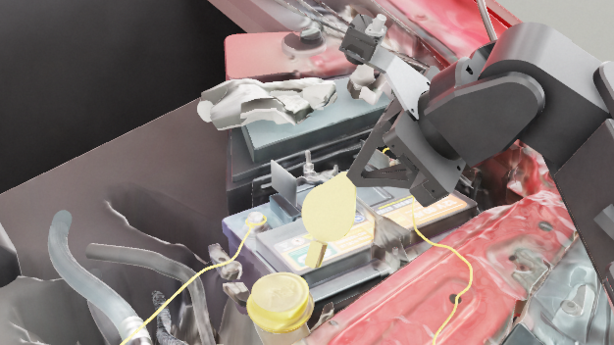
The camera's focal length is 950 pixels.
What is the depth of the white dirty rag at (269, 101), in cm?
114.7
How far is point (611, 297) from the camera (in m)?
0.539
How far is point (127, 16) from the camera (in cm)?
156.9
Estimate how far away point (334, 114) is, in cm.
112.6
